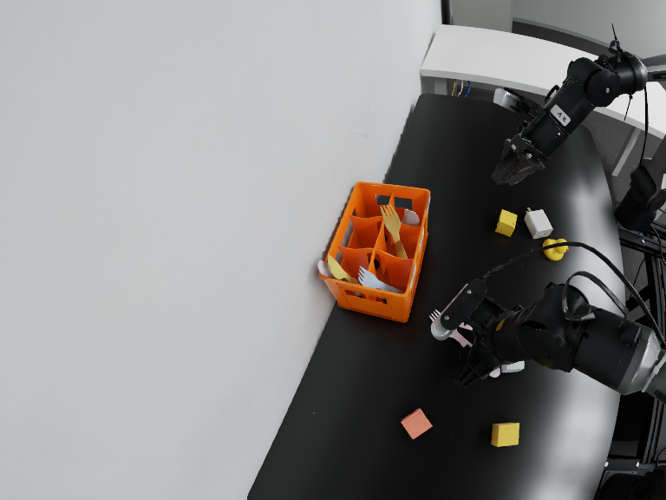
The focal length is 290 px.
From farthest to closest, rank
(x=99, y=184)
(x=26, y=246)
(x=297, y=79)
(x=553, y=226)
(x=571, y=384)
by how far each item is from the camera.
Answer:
(x=553, y=226) → (x=571, y=384) → (x=297, y=79) → (x=99, y=184) → (x=26, y=246)

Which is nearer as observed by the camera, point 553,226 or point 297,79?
point 297,79

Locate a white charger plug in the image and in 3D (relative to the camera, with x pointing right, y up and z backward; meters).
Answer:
[541,226], at (0.420, 0.048, -0.471)

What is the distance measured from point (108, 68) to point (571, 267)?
2.335 feet

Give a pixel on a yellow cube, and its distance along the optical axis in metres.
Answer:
[507,228], 0.495 metres

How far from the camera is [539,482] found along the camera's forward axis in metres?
0.267

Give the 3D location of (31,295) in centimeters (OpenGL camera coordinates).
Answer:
(-17.0, -2.6, -9.6)

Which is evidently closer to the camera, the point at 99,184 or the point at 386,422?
the point at 99,184

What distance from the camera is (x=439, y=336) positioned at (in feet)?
1.059

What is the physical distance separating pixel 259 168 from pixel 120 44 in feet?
0.587

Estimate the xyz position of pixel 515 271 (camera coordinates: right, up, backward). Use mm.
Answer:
(348, -41, -471)

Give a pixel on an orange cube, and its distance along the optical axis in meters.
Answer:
(416, 424), 0.358 meters

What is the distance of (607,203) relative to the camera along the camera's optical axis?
474 mm

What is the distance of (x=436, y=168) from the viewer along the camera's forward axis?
2.117 feet

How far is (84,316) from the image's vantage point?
0.433ft

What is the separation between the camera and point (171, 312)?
0.204 meters

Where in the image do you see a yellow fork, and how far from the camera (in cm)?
(394,220), 45.2 cm

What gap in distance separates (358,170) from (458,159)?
12.02 inches

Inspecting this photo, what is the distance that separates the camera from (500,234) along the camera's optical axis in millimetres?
517

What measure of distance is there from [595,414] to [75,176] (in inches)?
27.91

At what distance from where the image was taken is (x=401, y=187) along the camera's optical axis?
18.66 inches
